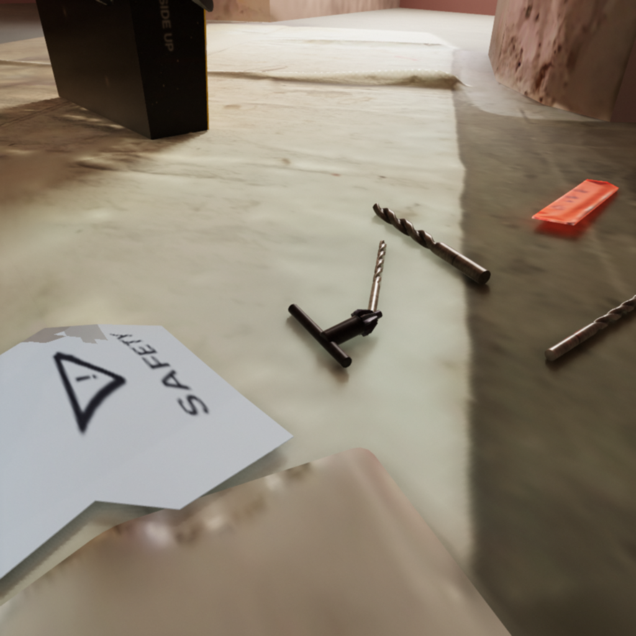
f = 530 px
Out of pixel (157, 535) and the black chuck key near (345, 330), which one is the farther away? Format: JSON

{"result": "black chuck key near (345, 330)"}

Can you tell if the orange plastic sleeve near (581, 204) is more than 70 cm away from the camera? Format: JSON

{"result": false}

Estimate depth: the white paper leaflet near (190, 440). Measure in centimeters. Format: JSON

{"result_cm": 20.0}

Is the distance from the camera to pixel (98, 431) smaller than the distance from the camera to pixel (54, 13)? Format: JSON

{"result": true}

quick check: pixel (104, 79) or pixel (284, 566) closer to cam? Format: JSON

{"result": "pixel (284, 566)"}

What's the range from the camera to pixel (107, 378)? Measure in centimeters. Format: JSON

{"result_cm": 23.1}

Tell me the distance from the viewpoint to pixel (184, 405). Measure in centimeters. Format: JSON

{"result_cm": 21.7}

